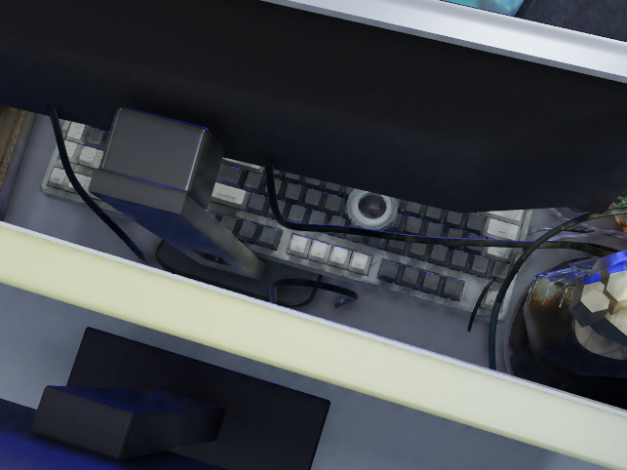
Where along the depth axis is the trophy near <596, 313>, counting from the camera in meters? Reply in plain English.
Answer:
The picture puts the trophy near <596, 313> at a depth of 0.768 metres.
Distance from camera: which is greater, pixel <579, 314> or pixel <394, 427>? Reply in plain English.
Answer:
Given pixel <579, 314> and pixel <394, 427>, the farther one from the lens is pixel <394, 427>.
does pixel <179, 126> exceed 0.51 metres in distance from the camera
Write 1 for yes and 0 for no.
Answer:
1
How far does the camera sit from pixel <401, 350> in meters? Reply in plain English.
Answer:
Along the camera's viewing axis, pixel <401, 350> is 0.593 metres out.
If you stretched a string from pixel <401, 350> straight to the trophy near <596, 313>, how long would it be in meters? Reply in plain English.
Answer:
The 3D distance between pixel <401, 350> and the trophy near <596, 313> comes to 0.231 metres.
